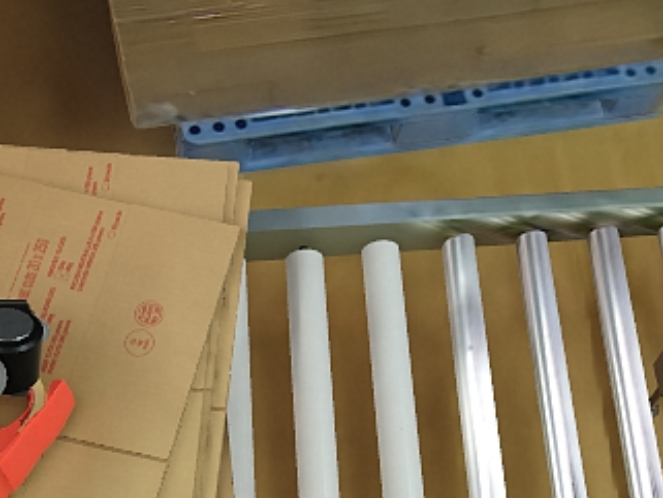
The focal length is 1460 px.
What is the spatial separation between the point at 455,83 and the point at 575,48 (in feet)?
0.795

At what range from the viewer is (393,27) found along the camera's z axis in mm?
2544

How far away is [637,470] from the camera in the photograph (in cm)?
181.6

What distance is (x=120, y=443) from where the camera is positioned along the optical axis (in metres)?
1.588

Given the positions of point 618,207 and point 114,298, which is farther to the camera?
point 618,207

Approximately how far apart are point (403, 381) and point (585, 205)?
1.149ft

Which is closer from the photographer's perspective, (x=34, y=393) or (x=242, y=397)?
(x=34, y=393)

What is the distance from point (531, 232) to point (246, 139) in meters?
0.927

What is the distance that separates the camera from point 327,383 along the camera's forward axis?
1.858m

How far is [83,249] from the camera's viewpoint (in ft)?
5.551

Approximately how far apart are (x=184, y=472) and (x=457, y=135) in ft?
4.739

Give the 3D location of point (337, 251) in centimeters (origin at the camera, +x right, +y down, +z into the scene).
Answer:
(0.9, 0.3, 199.0)

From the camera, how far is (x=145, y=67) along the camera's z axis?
8.182 feet

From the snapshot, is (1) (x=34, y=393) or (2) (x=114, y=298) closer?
(1) (x=34, y=393)

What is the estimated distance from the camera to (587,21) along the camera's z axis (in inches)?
104.90

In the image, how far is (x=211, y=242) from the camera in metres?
1.698

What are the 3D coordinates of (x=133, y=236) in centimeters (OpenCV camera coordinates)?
(-22.4, -1.4, 170.0)
